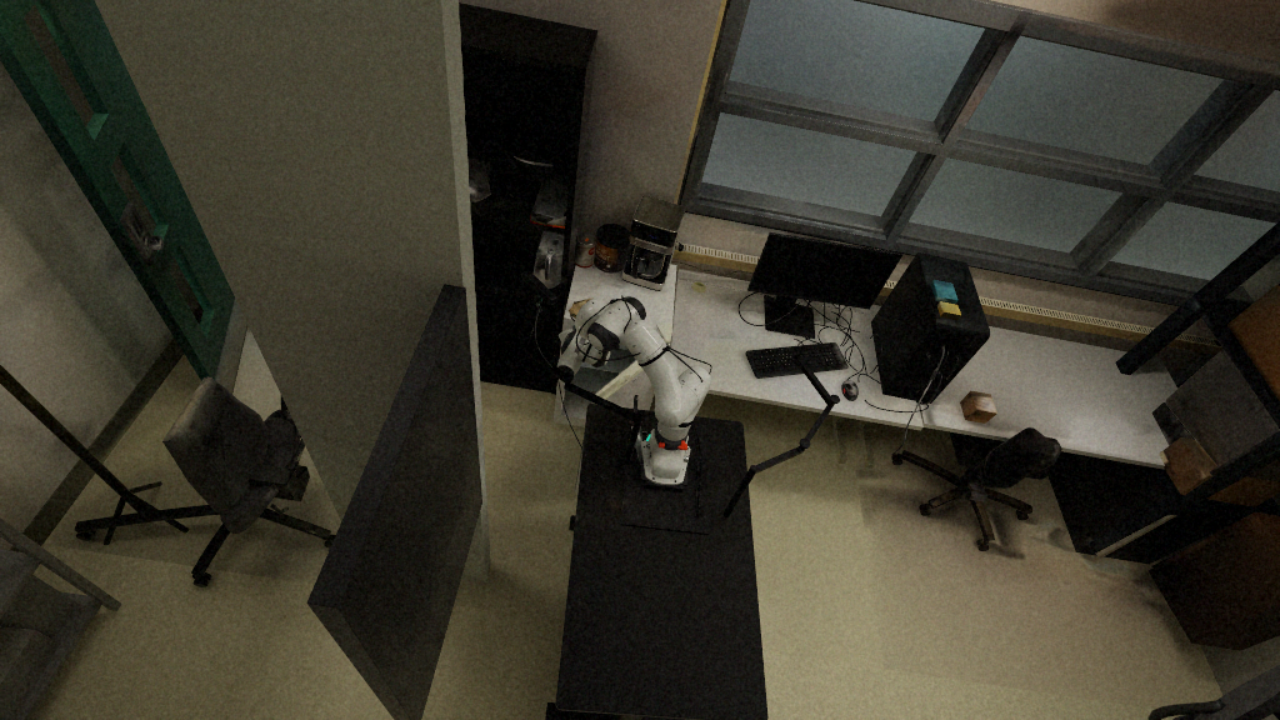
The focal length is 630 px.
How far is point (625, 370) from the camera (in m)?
2.60
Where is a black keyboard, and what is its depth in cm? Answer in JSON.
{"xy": [771, 360], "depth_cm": 290.5}
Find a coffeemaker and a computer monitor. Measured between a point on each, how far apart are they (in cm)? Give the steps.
Coffeemaker: at (646, 229), depth ~ 267.2 cm
Computer monitor: at (814, 261), depth ~ 280.7 cm
Difference in the image plane ~ 75.7 cm
Depth difference = 280.7 - 267.2 = 13.5 cm
Straight-line distance = sqrt(difference in the image plane**2 + depth difference**2) = sqrt(75.7**2 + 13.5**2) = 76.9 cm
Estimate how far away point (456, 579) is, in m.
1.94
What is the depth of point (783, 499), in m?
3.31
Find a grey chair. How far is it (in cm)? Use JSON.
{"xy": [225, 448], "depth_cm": 219.5}
